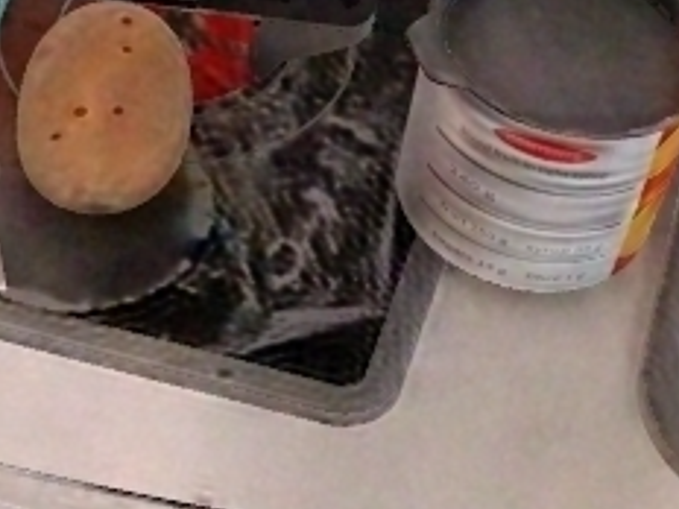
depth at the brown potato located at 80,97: 53.2 cm.
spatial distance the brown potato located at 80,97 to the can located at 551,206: 10.9 cm.
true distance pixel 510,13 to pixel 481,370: 8.2 cm.
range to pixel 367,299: 54.0 cm.
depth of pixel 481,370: 53.4 cm.
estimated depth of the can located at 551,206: 52.4 cm.
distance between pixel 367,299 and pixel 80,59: 8.6 cm.
